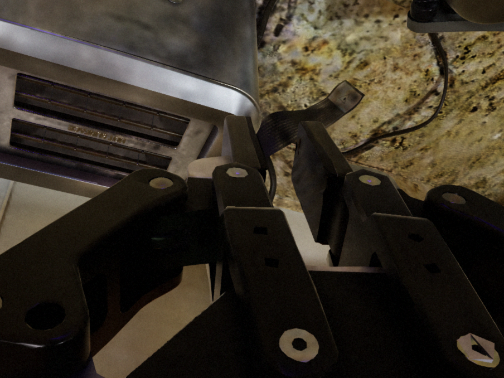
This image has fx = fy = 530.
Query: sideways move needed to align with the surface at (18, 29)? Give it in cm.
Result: Left 15 cm
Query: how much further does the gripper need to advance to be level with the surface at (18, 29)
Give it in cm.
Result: 24 cm
